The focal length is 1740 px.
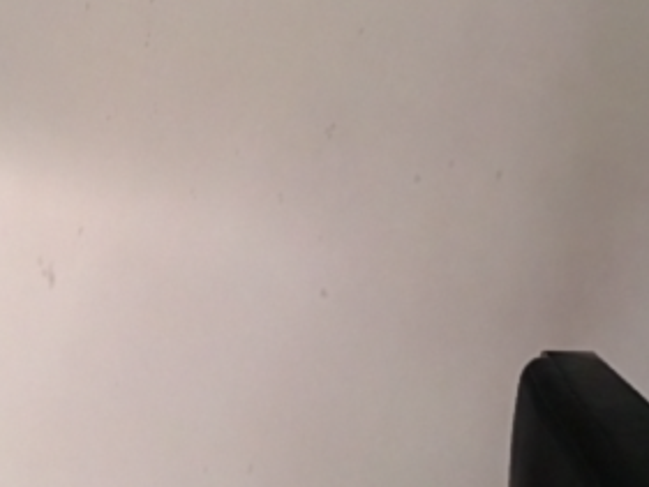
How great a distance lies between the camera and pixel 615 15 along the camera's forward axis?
311 mm

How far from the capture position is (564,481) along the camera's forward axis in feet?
0.360

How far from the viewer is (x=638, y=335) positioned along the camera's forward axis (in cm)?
28.8

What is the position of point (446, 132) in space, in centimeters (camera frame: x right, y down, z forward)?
(2.3, -2.1, 33.8)

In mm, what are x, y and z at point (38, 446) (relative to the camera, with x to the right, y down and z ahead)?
(-71, 50, 427)

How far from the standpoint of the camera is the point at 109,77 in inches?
17.70

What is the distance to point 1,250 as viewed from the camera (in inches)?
18.55

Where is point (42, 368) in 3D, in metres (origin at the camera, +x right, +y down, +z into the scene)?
(-0.071, 0.032, 0.436)

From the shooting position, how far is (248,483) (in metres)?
0.357

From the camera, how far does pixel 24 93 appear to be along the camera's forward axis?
0.486m

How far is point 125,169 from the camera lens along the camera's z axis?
430mm

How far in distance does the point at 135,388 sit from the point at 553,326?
12.9cm

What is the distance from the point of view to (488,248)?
321 mm
